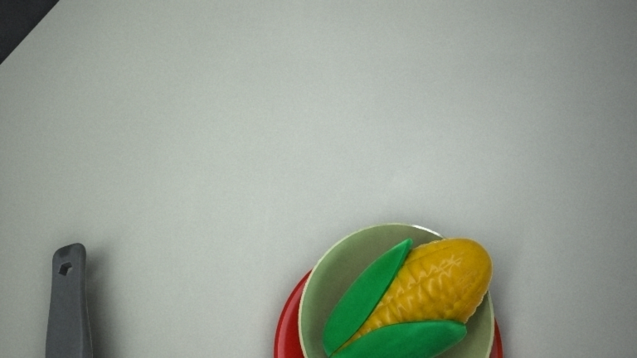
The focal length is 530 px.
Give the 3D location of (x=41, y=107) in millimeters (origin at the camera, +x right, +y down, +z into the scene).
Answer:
(-191, -49, 366)

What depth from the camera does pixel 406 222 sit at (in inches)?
11.10

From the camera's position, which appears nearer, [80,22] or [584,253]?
[584,253]

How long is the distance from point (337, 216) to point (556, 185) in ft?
0.382

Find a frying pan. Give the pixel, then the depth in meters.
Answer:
(70, 291), 0.268 meters

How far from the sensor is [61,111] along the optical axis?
36.1 centimetres

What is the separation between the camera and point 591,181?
10.86 inches

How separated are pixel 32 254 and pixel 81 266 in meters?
0.056

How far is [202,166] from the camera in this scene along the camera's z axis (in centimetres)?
32.0

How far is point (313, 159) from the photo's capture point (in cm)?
31.0

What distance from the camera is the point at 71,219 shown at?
0.318 metres

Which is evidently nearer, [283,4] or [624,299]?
[624,299]

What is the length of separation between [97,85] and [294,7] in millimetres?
147

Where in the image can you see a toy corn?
(436,293)

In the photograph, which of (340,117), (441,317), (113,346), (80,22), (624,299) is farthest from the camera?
(80,22)

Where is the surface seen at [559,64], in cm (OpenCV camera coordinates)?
(14.2, -6.8, 31.3)

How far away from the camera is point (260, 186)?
0.307m

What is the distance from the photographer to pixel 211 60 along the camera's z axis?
0.360 meters

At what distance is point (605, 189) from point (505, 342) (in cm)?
9.7
